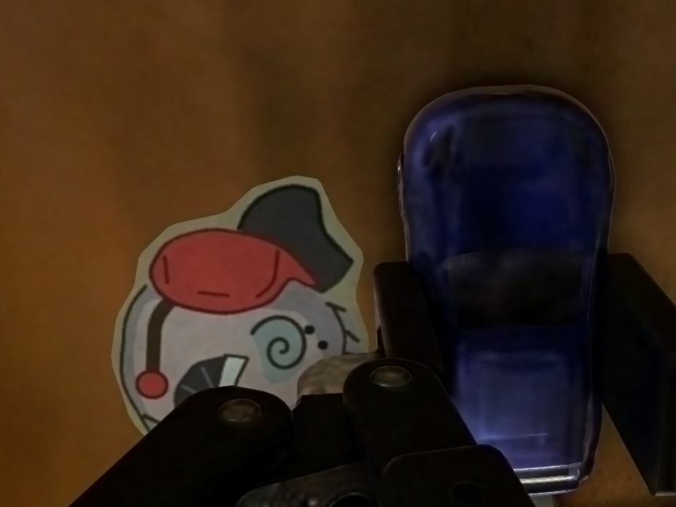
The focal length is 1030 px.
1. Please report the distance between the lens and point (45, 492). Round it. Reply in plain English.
Estimated at 0.20 m.
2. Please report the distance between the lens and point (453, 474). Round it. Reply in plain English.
Estimated at 0.10 m.
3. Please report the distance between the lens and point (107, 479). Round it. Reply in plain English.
Estimated at 0.11 m.
